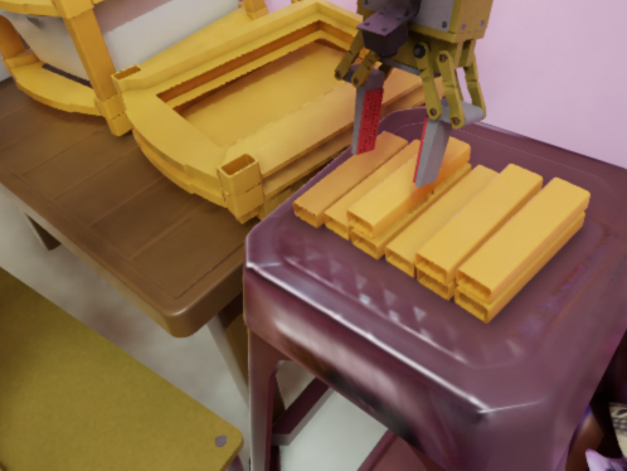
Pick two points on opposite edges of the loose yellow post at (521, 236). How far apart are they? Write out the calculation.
Real span ≈ 3.4 cm
Endpoints: (507, 222), (540, 254)
Apparent span = √((540 - 507)² + (254 - 222)²) = 46 px
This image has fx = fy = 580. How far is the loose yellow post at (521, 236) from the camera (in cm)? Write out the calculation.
Distance from the camera = focal length · real span / apparent span = 580 · 3.4 / 46 = 42.9 cm
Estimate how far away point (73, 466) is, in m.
0.59
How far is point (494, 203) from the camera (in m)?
0.48
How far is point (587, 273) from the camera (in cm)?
46.6
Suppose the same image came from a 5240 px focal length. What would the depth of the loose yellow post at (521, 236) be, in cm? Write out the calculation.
Distance from the camera = focal length · real span / apparent span = 5240 · 3.4 / 46 = 387.3 cm
